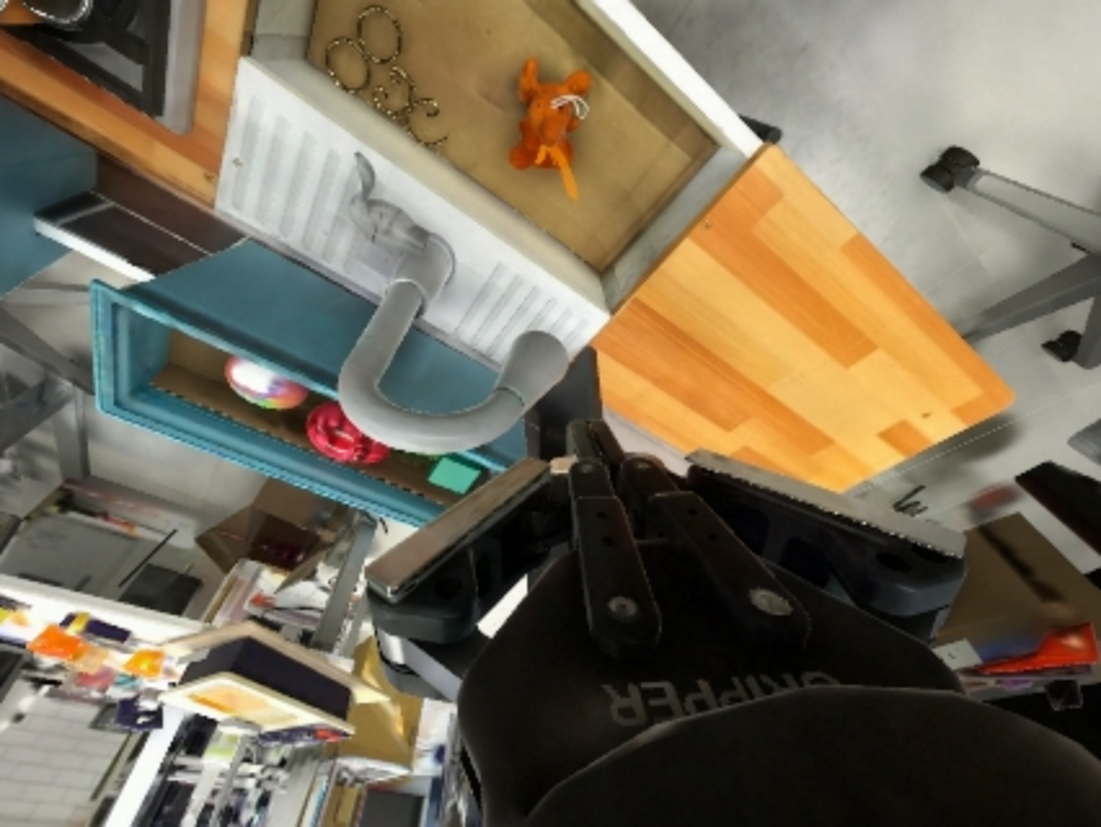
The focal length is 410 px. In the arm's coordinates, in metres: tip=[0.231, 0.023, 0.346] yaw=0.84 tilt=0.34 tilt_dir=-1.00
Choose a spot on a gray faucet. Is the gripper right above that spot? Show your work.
Gray faucet: at (541, 355)
Spot straight below the gripper: (562, 210)
Gap right in the picture ≈ -0.019 m
Gap up in the picture ≈ -0.009 m
Picture right, in the arm's axes = (cos(yaw), sin(yaw)) = (cos(0.84), sin(0.84)) = (0.667, 0.745)
Picture up, in the arm's axes = (-sin(yaw), cos(yaw)) = (-0.745, 0.667)
Move = gap right × picture right + gap up × picture up = -0.019 × (0.667, 0.745) + (-0.009) × (-0.745, 0.667) = (-0.006, -0.020) m
Target = tip + move = (0.231, 0.023) + (-0.006, -0.020) = (0.225, 0.003) m
Distance to move = √((-0.006)² + (-0.020)²) = 0.021 m
Lined up (within 0.02 m)? 0.021 ≥ 0.02, so no
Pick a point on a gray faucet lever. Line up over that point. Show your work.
Gray faucet lever: at (365, 213)
Spot straight below the gripper: (562, 210)
Gap right in the picture ≈ -0.145 m
Gap up in the picture ≈ 0.037 m
Picture right, in the arm's axes = (cos(yaw), sin(yaw)) = (cos(0.84), sin(0.84)) = (0.667, 0.745)
Picture up, in the arm's axes = (-sin(yaw), cos(yaw)) = (-0.745, 0.667)
Move = gap right × picture right + gap up × picture up = -0.145 × (0.667, 0.745) + 0.037 × (-0.745, 0.667) = (-0.124, -0.083) m
Target = tip + move = (0.231, 0.023) + (-0.124, -0.083) = (0.107, -0.060) m
Distance to move = √((-0.124)² + (-0.083)²) = 0.149 m
Already lined up (within 0.02 m)? 0.149 ≥ 0.02, so no
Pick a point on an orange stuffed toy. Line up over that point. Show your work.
Orange stuffed toy: at (541, 117)
Spot straight below the gripper: (562, 210)
Gap right in the picture ≈ -0.022 m
Gap up in the picture ≈ 0.081 m
Picture right, in the arm's axes = (cos(yaw), sin(yaw)) = (cos(0.84), sin(0.84)) = (0.667, 0.745)
Picture up, in the arm's axes = (-sin(yaw), cos(yaw)) = (-0.745, 0.667)
Move = gap right × picture right + gap up × picture up = -0.022 × (0.667, 0.745) + 0.081 × (-0.745, 0.667) = (-0.075, 0.038) m
Target = tip + move = (0.231, 0.023) + (-0.075, 0.038) = (0.156, 0.061) m
Distance to move = √((-0.075)² + 0.038²) = 0.084 m
Already lined up (within 0.02 m)? 0.084 ≥ 0.02, so no
